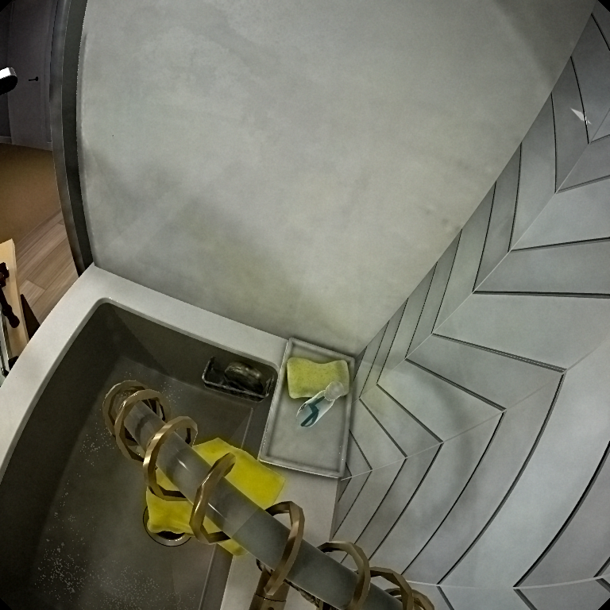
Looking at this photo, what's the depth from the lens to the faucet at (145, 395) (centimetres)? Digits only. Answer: 8.6
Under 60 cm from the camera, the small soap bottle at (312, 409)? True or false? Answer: true
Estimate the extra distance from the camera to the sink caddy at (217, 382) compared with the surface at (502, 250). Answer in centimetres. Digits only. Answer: 32.8
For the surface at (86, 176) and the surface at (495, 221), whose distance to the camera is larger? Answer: surface at (86, 176)
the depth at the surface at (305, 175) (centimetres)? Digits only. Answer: 34.8
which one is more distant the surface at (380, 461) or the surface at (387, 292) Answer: surface at (387, 292)
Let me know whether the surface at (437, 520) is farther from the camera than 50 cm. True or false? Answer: false
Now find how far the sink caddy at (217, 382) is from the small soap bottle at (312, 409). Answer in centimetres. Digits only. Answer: 24.9
